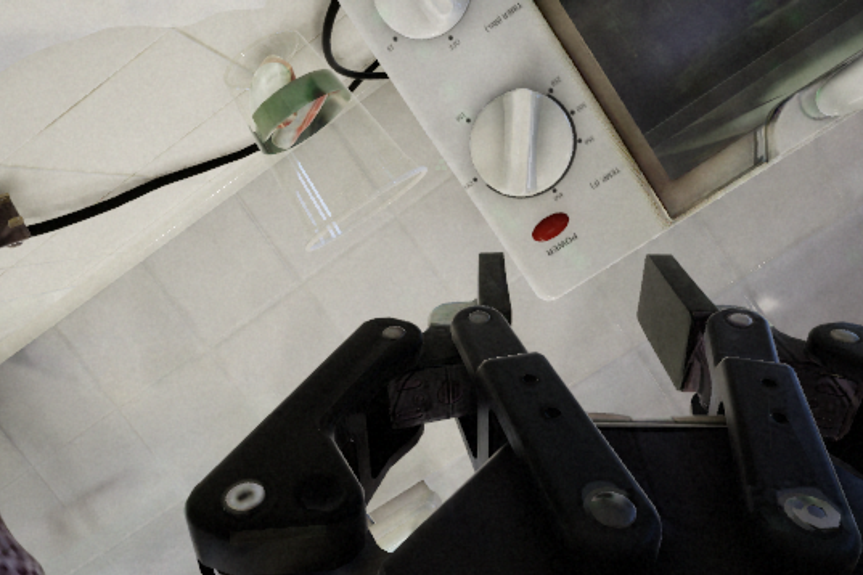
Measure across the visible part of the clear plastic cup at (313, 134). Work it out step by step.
True span: about 13.0 cm
Opposite edges: (250, 43), (371, 216)
Apparent span = sqrt((371 - 250)^2 + (216 - 43)^2) = 211 px
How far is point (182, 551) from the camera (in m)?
0.591
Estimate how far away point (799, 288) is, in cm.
52.7
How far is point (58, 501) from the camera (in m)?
0.589
